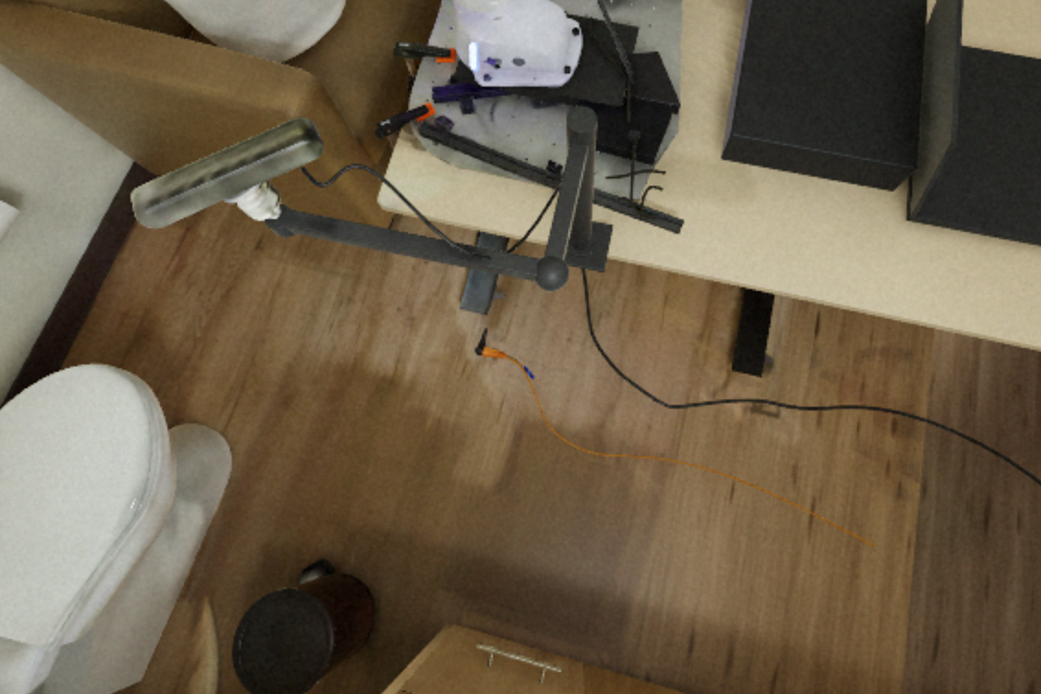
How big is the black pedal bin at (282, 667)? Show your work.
Actual size ≈ 33.5 cm
Opposite edges: (239, 680), (364, 582)
Size in pixels = √((364 - 239)² + (680 - 582)²) = 159 px
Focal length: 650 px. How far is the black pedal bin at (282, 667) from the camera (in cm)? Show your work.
Depth = focal length · actual size / size in pixels = 650 · 33.5 / 159 = 136.9 cm
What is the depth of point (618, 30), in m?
1.173
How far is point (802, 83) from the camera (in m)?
1.085
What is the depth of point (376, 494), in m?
1.679
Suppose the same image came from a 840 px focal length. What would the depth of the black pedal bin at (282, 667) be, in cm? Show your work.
Depth = focal length · actual size / size in pixels = 840 · 33.5 / 159 = 177.0 cm
